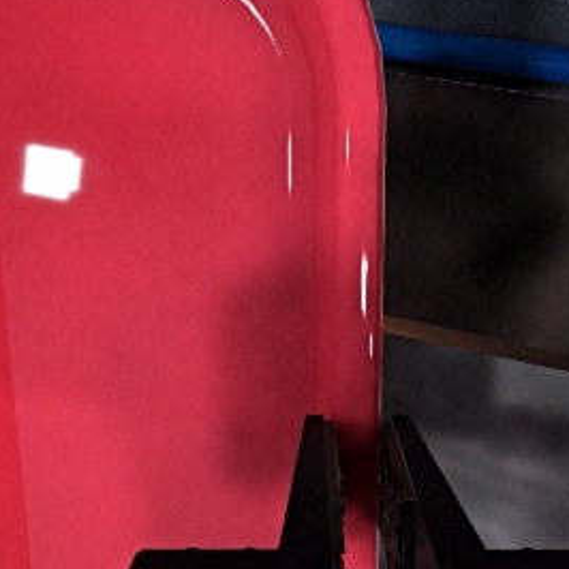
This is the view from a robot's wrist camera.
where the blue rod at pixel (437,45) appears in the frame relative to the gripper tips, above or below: above
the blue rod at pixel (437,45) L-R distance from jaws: right by 45 millimeters
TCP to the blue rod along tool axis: 203 millimeters
